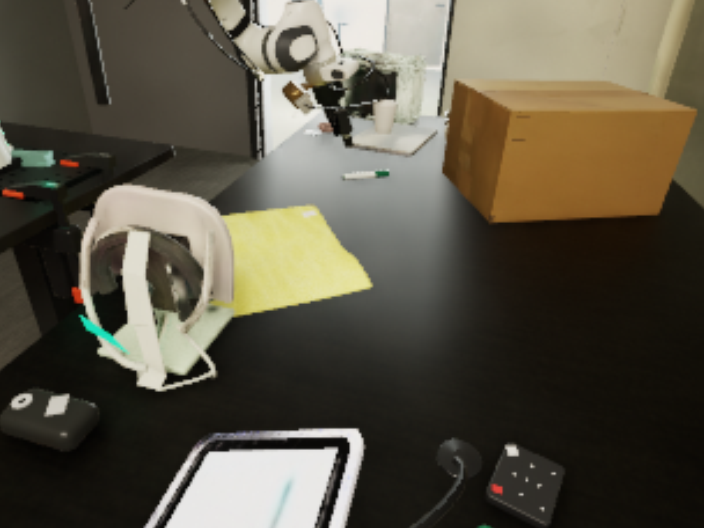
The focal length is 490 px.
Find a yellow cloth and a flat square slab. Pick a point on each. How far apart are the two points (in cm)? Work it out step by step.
Yellow cloth: at (306, 258), depth ≈ 95.4 cm
Flat square slab: at (420, 137), depth ≈ 164.9 cm
Difference in the image plane ≈ 49.2 cm
Depth difference = 164.9 − 95.4 = 69.5 cm
Distance = √(difference in the image plane² + depth difference²) = √(49.2² + 69.5²) = 85.2 cm
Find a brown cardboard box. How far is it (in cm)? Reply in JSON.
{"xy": [559, 126], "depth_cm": 104.3}
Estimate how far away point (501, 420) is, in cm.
62.6
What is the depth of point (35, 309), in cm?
104.9
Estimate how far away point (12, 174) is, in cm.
90.8
